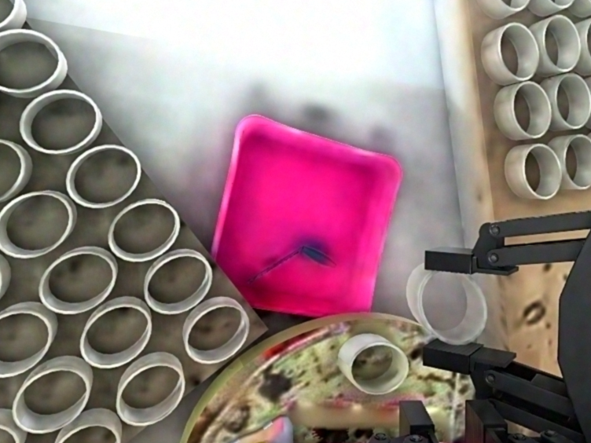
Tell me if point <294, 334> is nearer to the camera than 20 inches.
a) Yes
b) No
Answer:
a
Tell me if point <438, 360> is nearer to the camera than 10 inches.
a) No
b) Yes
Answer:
b
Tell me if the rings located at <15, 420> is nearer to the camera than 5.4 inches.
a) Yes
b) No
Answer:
b
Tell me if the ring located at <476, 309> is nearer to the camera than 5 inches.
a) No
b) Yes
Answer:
a
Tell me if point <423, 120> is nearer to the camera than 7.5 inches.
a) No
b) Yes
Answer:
a
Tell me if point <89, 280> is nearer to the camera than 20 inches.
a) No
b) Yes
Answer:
b
